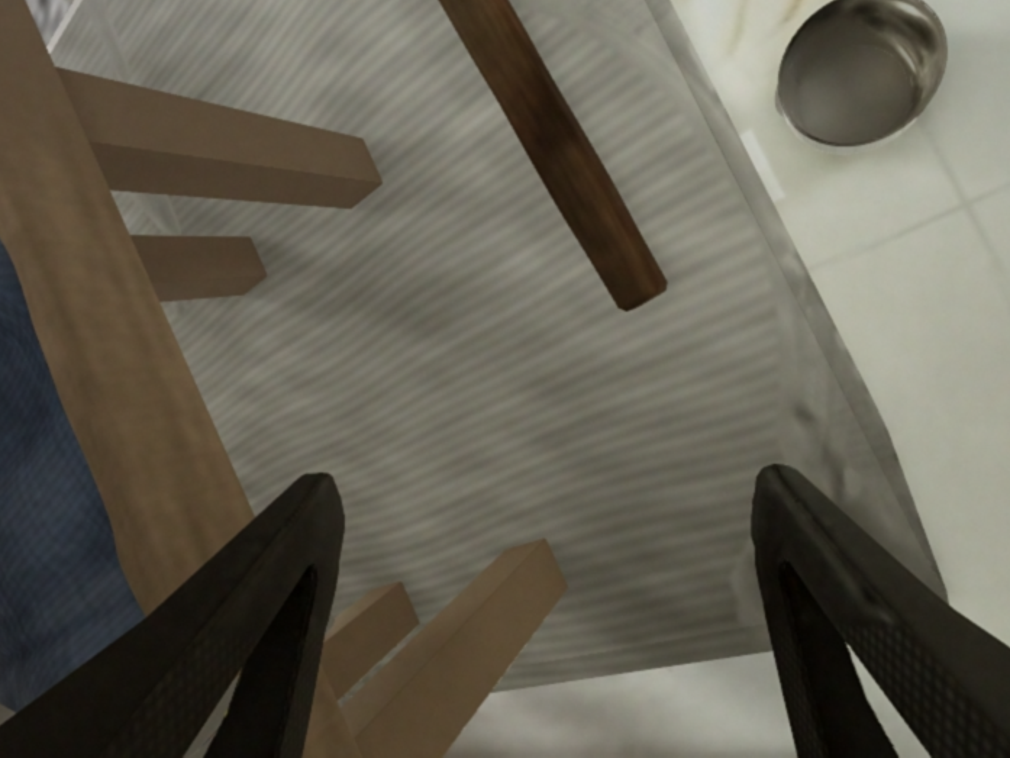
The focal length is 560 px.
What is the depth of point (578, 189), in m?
0.322
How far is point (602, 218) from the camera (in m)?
0.320
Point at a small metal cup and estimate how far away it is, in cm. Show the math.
Position in the image: (891, 36)
Endpoints: (809, 17), (914, 122)
Apparent size = sqrt((914 - 809)^2 + (122 - 17)^2) = 148 px
Real size: about 6.5 cm
Distance from the camera = focal length * real size / apparent size = 560 * 6.5 / 148 = 24.6 cm
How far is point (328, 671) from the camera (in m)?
0.400
